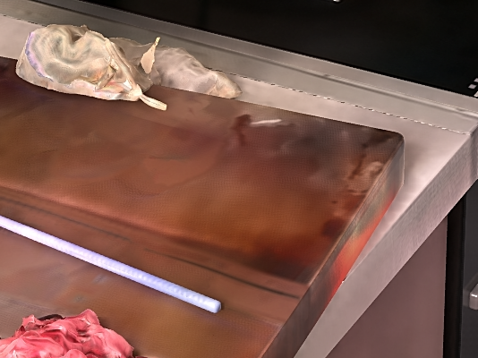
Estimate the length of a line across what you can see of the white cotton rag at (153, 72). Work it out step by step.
Physical span ≈ 15.4 cm
Edge pixels: (23, 49), (240, 88)
Apparent span = √((240 − 23)² + (88 − 49)²) = 220 px
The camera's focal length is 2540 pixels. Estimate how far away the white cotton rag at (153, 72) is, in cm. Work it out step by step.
Distance from the camera = focal length × physical span ÷ apparent span = 2540 × 15.4 ÷ 220 = 177.8 cm
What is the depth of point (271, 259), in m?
1.521
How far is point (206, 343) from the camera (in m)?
1.459
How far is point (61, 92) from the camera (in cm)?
168.1
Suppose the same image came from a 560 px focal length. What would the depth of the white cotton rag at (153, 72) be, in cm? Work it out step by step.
Distance from the camera = focal length × physical span ÷ apparent span = 560 × 15.4 ÷ 220 = 39.2 cm
